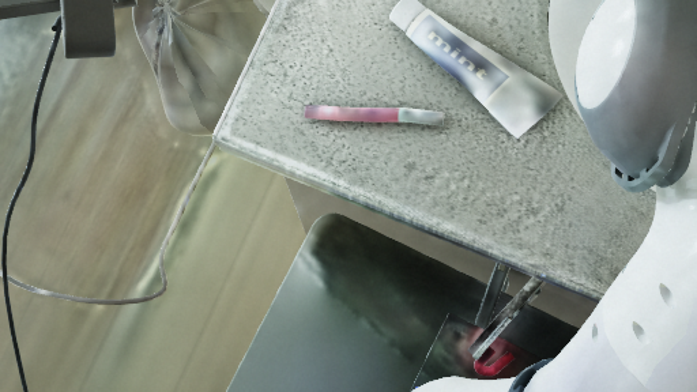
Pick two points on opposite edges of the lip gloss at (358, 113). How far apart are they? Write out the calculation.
Real span ≈ 12.1 cm
Endpoints: (305, 110), (443, 118)
Span in pixels = √((443 - 305)² + (118 - 110)²) = 138 px
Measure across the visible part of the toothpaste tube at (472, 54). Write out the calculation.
Real span ≈ 13.9 cm
Endpoints: (424, 9), (541, 118)
Span in pixels = √((541 - 424)² + (118 - 9)²) = 160 px
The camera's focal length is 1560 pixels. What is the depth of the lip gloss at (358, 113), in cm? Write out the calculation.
Depth = focal length · real span / span in pixels = 1560 · 12.1 / 138 = 136.8 cm
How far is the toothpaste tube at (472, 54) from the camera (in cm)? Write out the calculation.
Depth = focal length · real span / span in pixels = 1560 · 13.9 / 160 = 135.5 cm
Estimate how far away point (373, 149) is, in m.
1.369
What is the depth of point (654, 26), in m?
0.810
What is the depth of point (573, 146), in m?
1.358
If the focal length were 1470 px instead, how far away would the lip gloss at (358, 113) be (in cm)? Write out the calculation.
Depth = focal length · real span / span in pixels = 1470 · 12.1 / 138 = 128.9 cm
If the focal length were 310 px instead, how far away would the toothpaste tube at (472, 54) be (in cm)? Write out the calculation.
Depth = focal length · real span / span in pixels = 310 · 13.9 / 160 = 26.9 cm
